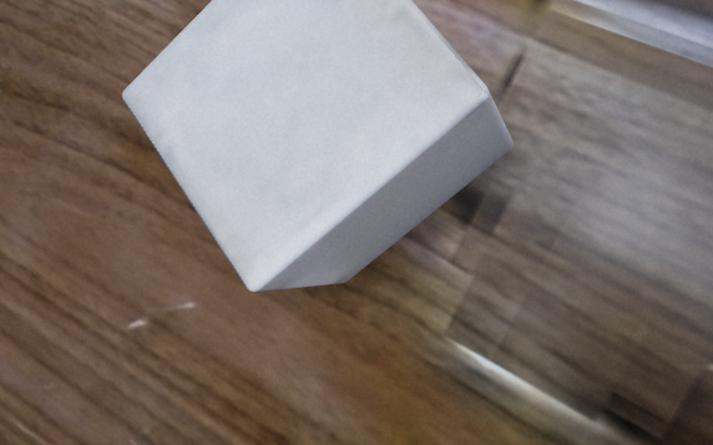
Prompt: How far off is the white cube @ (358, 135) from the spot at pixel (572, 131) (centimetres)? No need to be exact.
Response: 6cm

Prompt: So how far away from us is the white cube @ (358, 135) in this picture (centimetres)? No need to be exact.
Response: 11cm

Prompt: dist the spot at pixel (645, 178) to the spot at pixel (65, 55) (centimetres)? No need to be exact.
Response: 17cm

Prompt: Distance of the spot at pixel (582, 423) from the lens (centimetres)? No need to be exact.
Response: 14cm

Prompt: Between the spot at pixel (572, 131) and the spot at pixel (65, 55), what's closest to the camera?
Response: the spot at pixel (572, 131)

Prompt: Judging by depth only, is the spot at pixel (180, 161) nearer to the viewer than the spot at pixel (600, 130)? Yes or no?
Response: yes

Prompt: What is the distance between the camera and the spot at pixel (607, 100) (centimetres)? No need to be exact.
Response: 14cm

